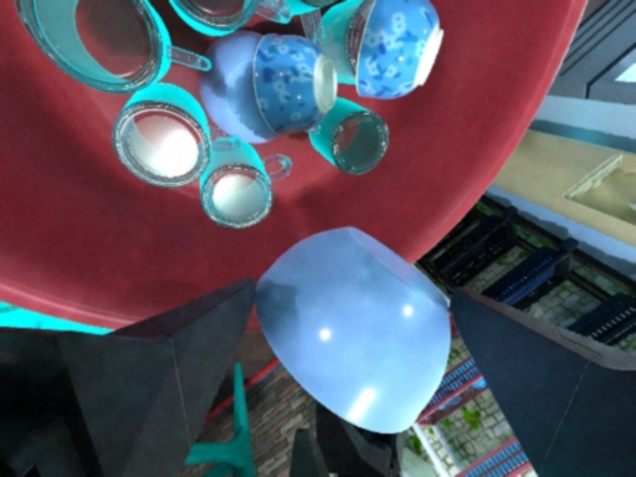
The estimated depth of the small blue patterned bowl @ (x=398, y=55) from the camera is 192 mm.
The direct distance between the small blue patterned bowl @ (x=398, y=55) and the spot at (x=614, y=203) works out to 1269 mm.
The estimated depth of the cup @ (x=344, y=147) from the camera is 248 mm.
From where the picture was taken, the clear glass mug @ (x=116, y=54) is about 148 mm away.
